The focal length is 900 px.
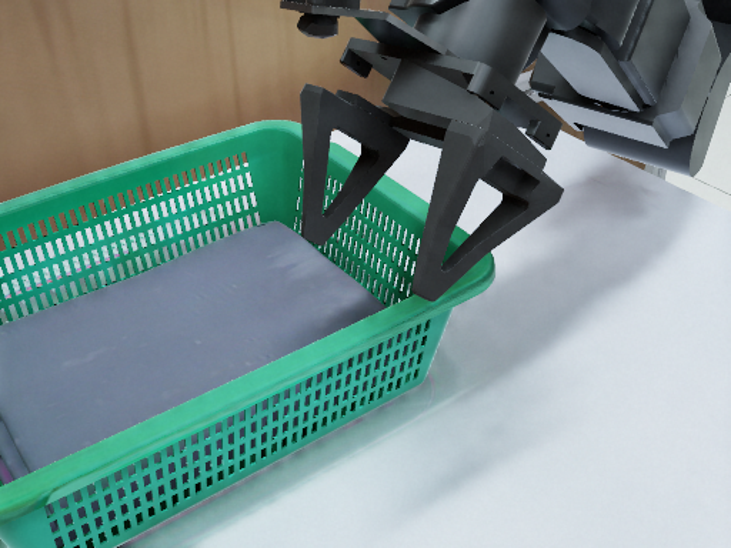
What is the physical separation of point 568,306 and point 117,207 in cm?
34.7

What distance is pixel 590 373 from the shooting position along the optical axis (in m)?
0.631

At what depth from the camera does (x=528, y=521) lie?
52.9cm

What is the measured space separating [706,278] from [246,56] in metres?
0.475

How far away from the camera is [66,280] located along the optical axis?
2.135ft

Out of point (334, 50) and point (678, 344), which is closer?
point (678, 344)

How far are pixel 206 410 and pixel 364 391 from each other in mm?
141

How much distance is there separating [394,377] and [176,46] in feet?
1.371

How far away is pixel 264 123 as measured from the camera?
71.3 centimetres

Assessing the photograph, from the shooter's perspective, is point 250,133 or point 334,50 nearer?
point 250,133

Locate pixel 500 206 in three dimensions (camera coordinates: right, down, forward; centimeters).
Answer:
(6.2, -3.1, 41.6)

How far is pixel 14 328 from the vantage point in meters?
0.607

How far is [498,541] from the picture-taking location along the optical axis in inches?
20.39

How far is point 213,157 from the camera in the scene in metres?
0.689

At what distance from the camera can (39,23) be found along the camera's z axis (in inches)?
29.30

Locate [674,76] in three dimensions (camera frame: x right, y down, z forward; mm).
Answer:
(199, -128, 580)

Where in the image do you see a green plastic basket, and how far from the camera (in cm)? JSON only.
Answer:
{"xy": [36, 530], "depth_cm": 45.6}

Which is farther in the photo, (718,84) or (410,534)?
(718,84)
